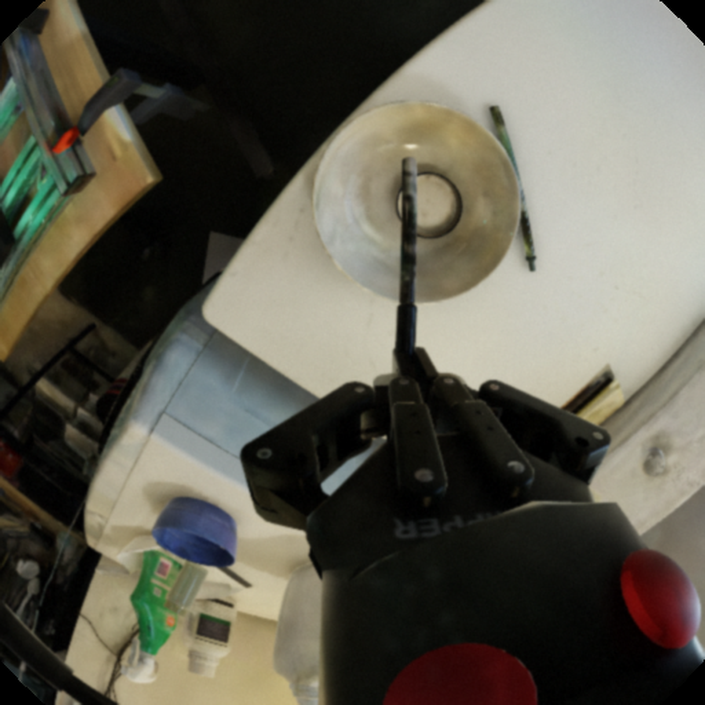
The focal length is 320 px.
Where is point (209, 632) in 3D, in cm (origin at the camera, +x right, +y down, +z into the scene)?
(-32.2, 63.3, 48.1)

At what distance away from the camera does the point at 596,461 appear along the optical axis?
0.278 ft

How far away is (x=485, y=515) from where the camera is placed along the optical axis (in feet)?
0.223

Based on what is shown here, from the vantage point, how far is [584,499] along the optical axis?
0.222 feet

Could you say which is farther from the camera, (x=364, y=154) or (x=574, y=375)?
(x=574, y=375)

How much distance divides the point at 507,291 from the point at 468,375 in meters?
0.097

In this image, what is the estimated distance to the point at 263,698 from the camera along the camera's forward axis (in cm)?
55.2

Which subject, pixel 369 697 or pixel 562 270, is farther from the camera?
pixel 562 270

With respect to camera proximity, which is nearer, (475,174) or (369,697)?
(369,697)

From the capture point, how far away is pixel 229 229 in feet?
3.679

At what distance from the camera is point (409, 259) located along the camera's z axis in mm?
157

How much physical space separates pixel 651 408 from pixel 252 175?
4.202 ft

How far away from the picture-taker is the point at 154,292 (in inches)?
49.12

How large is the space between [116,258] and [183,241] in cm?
38.6

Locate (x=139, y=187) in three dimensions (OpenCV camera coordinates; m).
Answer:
(-0.260, -0.201, 0.299)

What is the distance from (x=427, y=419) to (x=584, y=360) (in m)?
0.328

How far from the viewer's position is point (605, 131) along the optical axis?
0.582ft
